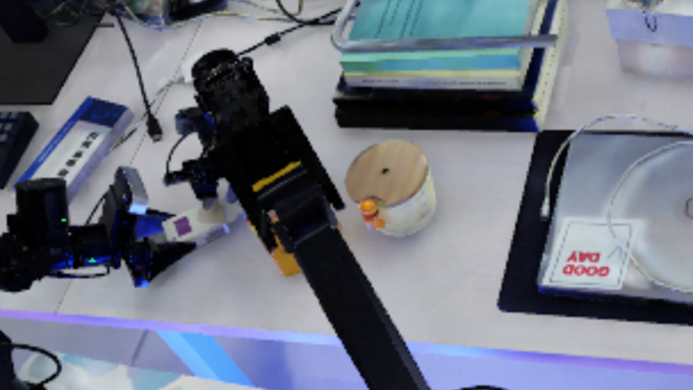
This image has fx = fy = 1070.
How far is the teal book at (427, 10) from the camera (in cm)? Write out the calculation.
Real size ≈ 25.6 cm
Opposite edges: (355, 15), (535, 3)
Size in pixels = √((535 - 355)² + (15 - 3)²) = 180 px
Distance from the camera = focal length · real size / size in pixels = 1070 · 25.6 / 180 = 152.2 cm
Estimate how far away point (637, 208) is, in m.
1.236
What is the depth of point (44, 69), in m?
1.769
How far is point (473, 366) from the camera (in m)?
2.055
